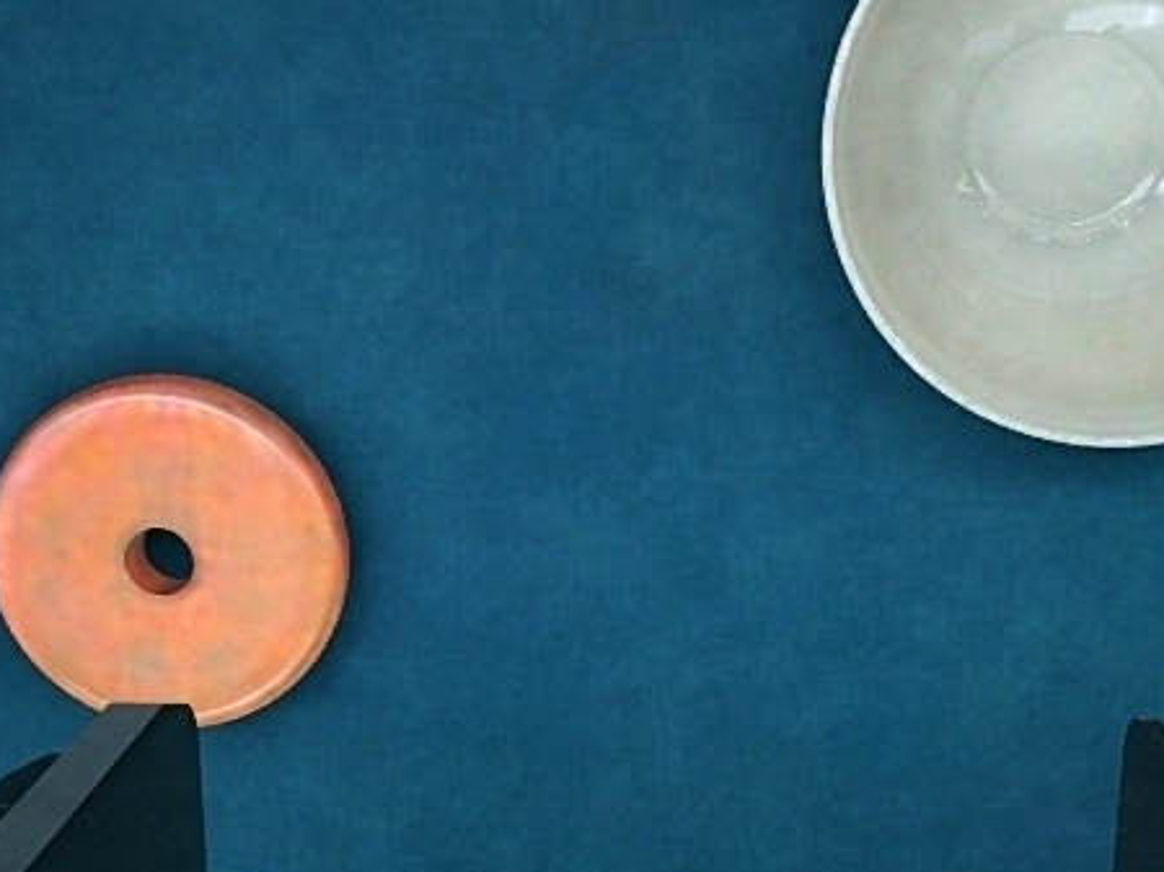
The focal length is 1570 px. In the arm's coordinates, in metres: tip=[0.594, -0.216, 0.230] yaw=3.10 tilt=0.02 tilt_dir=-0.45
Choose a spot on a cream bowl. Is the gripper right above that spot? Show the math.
Cream bowl: pixel (1025, 166)
Spot straight below the gripper: (680, 380)
Error right in the picture ≈ 0.078 m
Error up in the picture ≈ 0.051 m
Picture right, in the arm's axes = (cos(yaw), sin(yaw)) = (cos(3.10), sin(3.10)) = (-0.999, 0.042)
Picture up, in the arm's axes = (-sin(yaw), cos(yaw)) = (-0.042, -0.999)
Move = error right × picture right + error up × picture up = 0.078 × (-0.999, 0.042) + 0.051 × (-0.042, -0.999) = (-0.080, -0.048) m
Goal = tip + move = (0.594, -0.216) + (-0.080, -0.048) = (0.514, -0.264) m
Distance to move = √((-0.080)² + (-0.048)²) = 0.093 m
Lined up (within 0.02 m)? 0.093 ≥ 0.02, so no
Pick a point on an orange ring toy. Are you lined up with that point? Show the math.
Orange ring toy: pixel (278, 513)
Spot straight below the gripper: (680, 380)
Error right in the picture ≈ -0.095 m
Error up in the picture ≈ -0.030 m
Picture right, in the arm's axes = (cos(yaw), sin(yaw)) = (cos(3.10), sin(3.10)) = (-0.999, 0.042)
Picture up, in the arm's axes = (-sin(yaw), cos(yaw)) = (-0.042, -0.999)
Move = error right × picture right + error up × picture up = -0.095 × (-0.999, 0.042) + (-0.030) × (-0.042, -0.999) = (0.096, 0.026) m
Goal = tip + move = (0.594, -0.216) + (0.096, 0.026) = (0.690, -0.190) m
Distance to move = √(0.096² + 0.026²) = 0.099 m
Lined up (within 0.02 m)? 0.099 ≥ 0.02, so no
